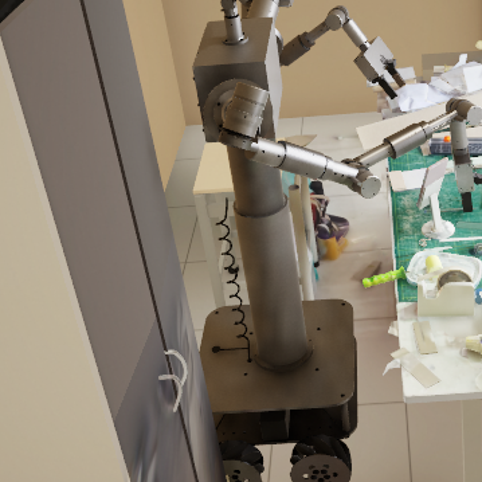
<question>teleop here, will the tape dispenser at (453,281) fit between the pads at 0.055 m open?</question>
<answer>Nope.</answer>
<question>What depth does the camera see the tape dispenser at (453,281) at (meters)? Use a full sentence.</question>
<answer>The distance between the lens and the tape dispenser at (453,281) is 2.21 m.</answer>
